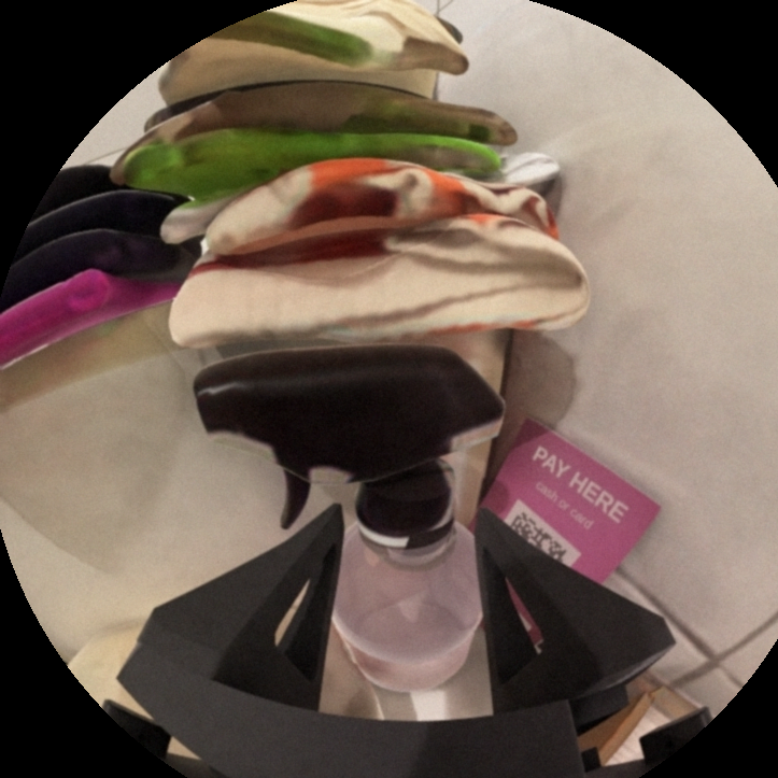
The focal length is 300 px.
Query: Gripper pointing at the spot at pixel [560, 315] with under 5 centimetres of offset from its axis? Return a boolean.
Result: False
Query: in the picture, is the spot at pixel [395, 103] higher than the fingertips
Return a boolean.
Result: True
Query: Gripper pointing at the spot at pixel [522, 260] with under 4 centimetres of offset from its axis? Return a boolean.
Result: False
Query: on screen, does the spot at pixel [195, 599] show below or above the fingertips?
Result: Below
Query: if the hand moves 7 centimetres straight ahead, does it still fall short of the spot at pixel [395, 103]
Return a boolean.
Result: False
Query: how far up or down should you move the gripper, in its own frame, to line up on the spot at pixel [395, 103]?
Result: 15.7 centimetres up
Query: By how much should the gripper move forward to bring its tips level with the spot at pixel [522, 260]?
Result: Around 1.6 centimetres
